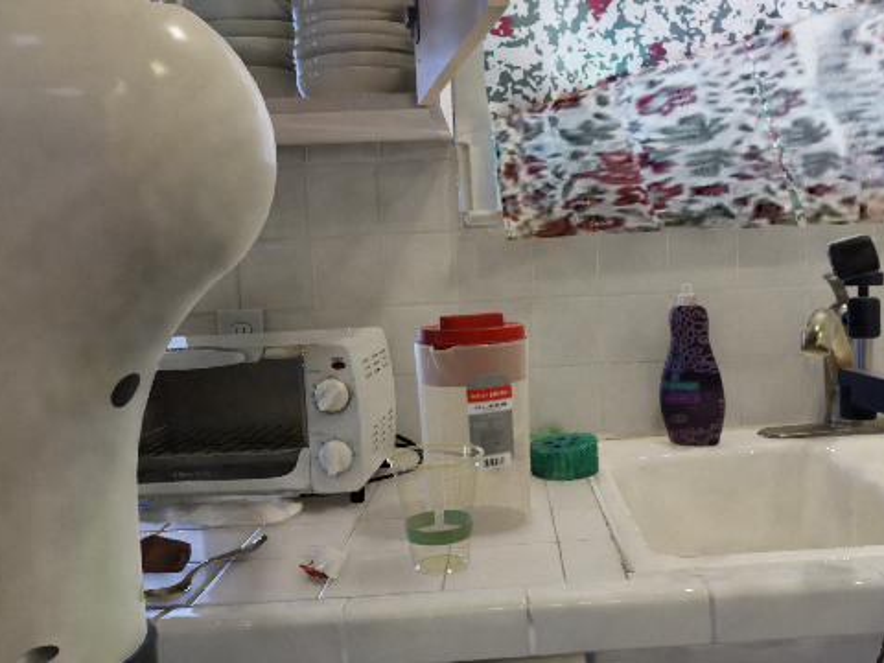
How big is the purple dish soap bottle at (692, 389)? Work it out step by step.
Physical span ≈ 21.2 cm
Endpoints: (692, 305), (692, 447)
Span in pixels = 447 - 305 = 142 px
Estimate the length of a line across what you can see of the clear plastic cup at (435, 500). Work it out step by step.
Physical span ≈ 13.0 cm
Endpoints: (435, 444), (435, 576)
Span in pixels = 576 - 444 = 132 px
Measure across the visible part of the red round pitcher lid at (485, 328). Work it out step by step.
Physical span ≈ 11.3 cm
Endpoints: (420, 335), (524, 324)
Span in pixels = √((524 - 420)² + (335 - 324)²) = 105 px
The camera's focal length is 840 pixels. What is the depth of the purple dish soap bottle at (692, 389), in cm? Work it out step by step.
Distance from the camera = focal length · physical span / span in pixels = 840 · 21.2 / 142 = 125.4 cm
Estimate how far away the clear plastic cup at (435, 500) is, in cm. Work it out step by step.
Distance from the camera = focal length · physical span / span in pixels = 840 · 13.0 / 132 = 82.7 cm
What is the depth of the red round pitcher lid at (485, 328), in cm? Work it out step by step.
Distance from the camera = focal length · physical span / span in pixels = 840 · 11.3 / 105 = 90.4 cm
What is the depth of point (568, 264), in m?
1.316
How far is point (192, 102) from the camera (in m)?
0.268
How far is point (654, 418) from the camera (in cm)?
134.6
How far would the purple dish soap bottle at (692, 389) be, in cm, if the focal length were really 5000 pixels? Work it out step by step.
Distance from the camera = focal length · physical span / span in pixels = 5000 · 21.2 / 142 = 746.5 cm
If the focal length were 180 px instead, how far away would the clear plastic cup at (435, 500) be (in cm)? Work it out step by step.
Distance from the camera = focal length · physical span / span in pixels = 180 · 13.0 / 132 = 17.7 cm
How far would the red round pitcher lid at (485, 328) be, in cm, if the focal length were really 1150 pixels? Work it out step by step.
Distance from the camera = focal length · physical span / span in pixels = 1150 · 11.3 / 105 = 123.8 cm
